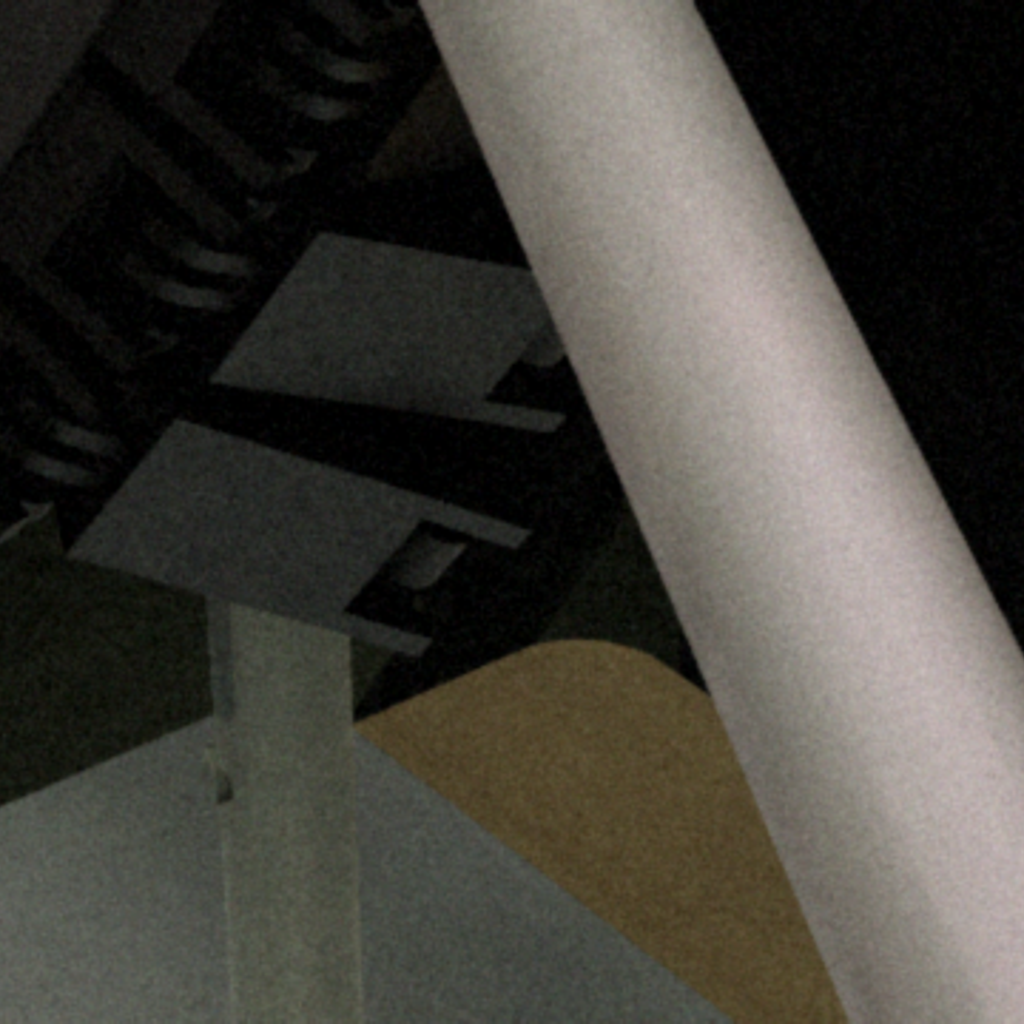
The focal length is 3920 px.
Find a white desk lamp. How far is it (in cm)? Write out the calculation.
Pixel: (854, 755)
Opposite edges: (666, 585), (921, 458)
Size in pixels = sqrt((921 - 666)**2 + (585 - 458)**2) = 285 px
Real size ~ 2.3 cm
Distance from the camera = focal length * real size / size in pixels = 3920 * 2.3 / 285 = 31.6 cm
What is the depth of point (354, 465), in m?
0.471
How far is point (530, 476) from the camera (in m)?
0.494
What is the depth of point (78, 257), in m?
0.450
